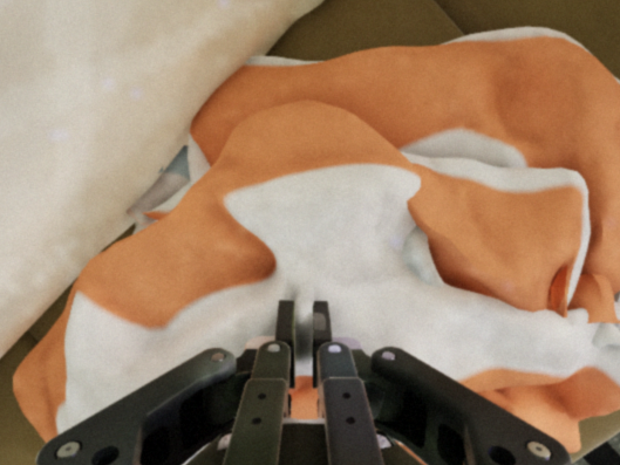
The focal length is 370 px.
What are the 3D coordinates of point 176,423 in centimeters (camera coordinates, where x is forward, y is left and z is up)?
(10.7, 4.0, -5.7)

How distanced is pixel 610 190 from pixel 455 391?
0.568 feet

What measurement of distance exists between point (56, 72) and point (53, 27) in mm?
19

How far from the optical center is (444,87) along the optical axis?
0.222m

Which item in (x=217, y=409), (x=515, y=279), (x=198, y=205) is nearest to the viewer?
(x=217, y=409)

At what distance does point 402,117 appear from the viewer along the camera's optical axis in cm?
23.4

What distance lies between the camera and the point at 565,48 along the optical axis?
0.727 ft

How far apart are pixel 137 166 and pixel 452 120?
0.695 feet

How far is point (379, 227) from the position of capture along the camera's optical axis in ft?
0.597

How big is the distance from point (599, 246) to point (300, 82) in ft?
0.698

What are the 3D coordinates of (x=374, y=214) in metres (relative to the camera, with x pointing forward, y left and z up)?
(0.178, -0.031, 0.008)

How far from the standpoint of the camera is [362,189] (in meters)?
0.174

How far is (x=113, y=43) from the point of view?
0.156 meters

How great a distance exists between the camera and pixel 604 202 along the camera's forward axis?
0.680ft

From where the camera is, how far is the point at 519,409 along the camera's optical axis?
0.721 feet

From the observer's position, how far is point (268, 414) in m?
0.093

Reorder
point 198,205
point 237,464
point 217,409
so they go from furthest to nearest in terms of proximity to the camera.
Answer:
point 198,205 → point 217,409 → point 237,464

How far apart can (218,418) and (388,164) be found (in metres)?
0.136

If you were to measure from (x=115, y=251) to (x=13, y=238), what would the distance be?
0.053 meters

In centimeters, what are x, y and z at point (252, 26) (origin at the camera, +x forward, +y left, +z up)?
(24.0, 3.7, 13.3)

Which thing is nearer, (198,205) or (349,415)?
(349,415)

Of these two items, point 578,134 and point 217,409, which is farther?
point 578,134

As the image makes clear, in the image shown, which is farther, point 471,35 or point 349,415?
point 471,35
